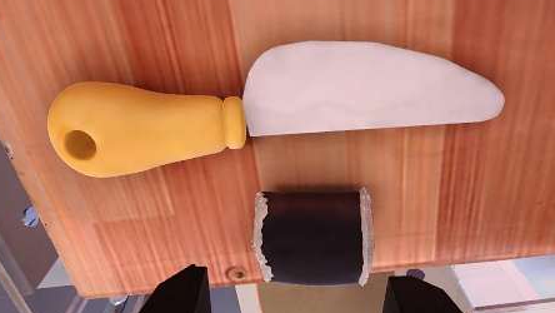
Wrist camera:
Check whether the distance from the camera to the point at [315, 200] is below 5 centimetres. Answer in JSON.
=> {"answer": false}
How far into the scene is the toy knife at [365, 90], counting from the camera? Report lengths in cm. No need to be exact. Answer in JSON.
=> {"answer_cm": 11}
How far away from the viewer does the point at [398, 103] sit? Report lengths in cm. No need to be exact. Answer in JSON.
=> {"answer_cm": 11}
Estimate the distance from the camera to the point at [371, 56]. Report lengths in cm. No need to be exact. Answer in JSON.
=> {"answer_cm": 11}
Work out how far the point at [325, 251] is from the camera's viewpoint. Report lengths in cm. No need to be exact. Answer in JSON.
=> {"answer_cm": 11}
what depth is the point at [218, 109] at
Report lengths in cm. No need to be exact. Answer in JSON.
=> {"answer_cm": 11}
